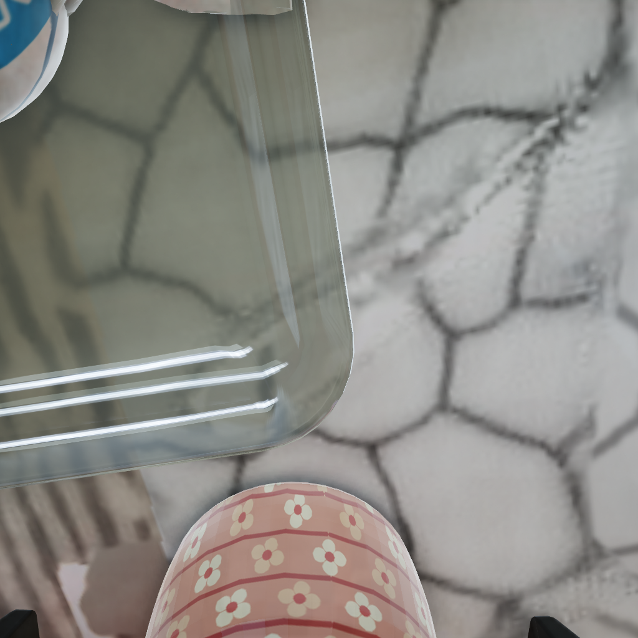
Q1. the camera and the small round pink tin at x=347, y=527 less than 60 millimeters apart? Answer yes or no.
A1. No.

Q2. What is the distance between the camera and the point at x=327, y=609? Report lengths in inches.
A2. 3.6 inches.

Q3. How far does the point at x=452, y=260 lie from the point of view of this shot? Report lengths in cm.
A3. 11.0 centimeters.

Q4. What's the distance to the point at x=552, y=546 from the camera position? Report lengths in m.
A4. 0.129 meters.

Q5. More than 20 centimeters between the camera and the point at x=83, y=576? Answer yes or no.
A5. No.

